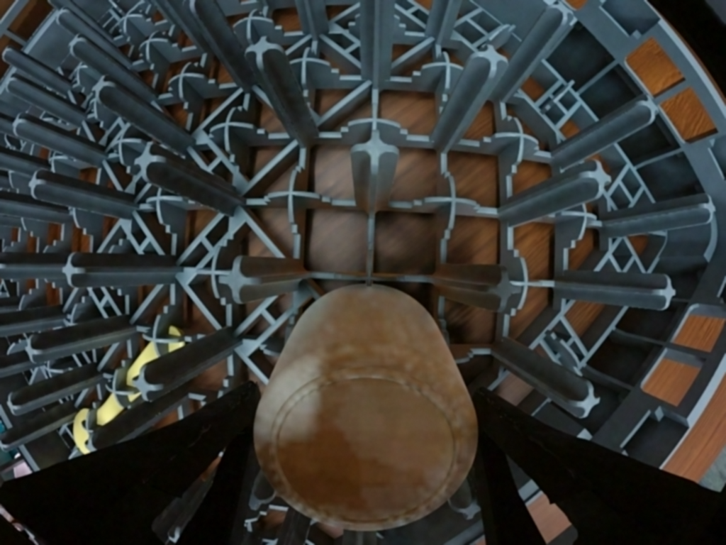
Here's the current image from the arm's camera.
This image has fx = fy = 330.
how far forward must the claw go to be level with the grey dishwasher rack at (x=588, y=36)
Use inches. Approximately 3.6 inches.
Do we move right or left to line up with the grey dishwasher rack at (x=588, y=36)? Right.
